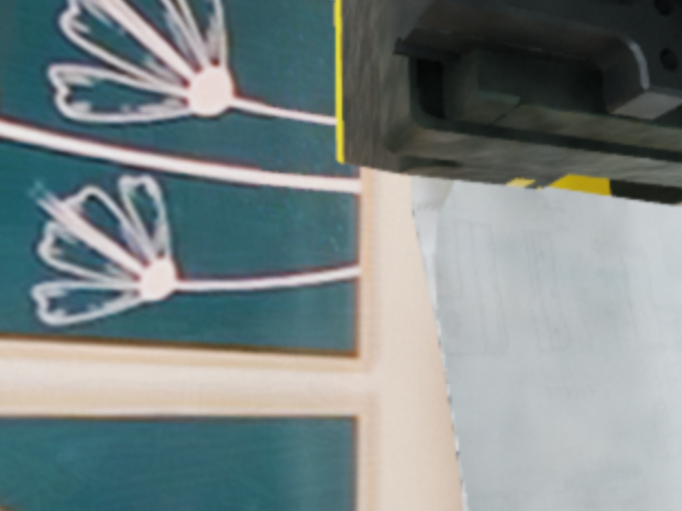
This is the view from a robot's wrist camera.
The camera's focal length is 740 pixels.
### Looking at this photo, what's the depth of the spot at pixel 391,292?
The depth is 62.1 cm.

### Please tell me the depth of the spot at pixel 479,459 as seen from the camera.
Estimated at 23.8 cm.

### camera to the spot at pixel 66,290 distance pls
47.9 cm.

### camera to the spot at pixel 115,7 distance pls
53.2 cm or so.

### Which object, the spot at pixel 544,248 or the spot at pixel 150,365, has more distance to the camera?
The spot at pixel 150,365.

